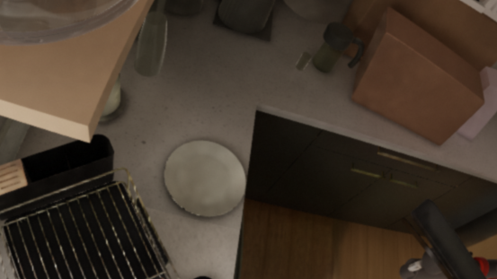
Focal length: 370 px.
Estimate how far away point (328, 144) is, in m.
1.389
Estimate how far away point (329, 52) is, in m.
1.272
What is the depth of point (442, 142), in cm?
131.4
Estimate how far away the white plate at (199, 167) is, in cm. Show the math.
Real span: about 21.9 cm
Opposite edges: (164, 178), (245, 178)
Span in pixels = 245 - 164 = 81 px
Distance = focal length * real span / span in pixels = 370 * 21.9 / 81 = 100.0 cm
